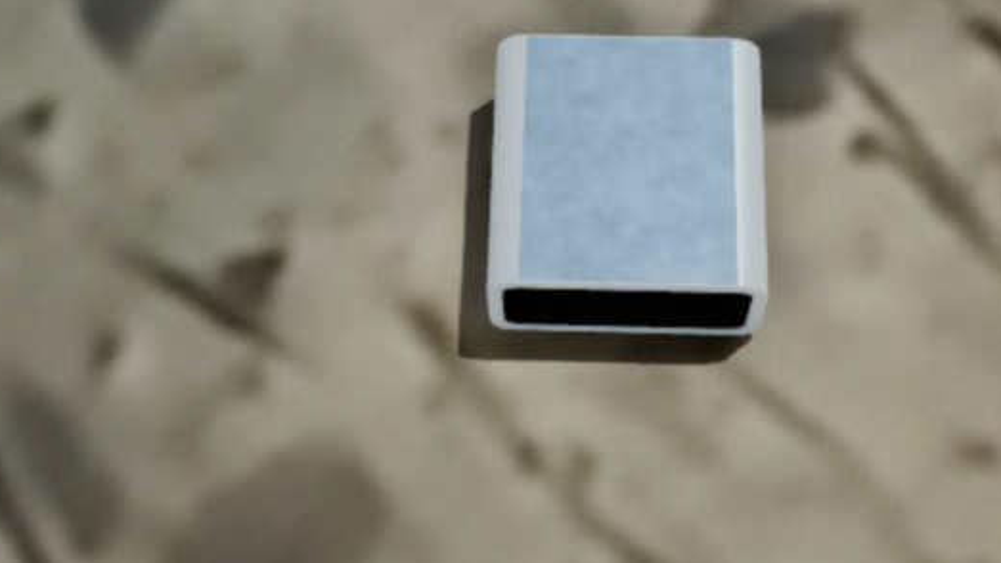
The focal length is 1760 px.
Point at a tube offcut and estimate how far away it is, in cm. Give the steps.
Position in the image: (626, 215)
Edge pixels: (625, 332), (633, 36)
Span in pixels = √((633 - 625)² + (332 - 36)²) = 296 px
Actual span ≈ 3.3 cm
Distance from the camera = focal length × actual span / span in pixels = 1760 × 3.3 / 296 = 19.6 cm
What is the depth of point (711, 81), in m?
0.193
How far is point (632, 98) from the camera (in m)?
0.192
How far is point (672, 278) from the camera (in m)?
0.183
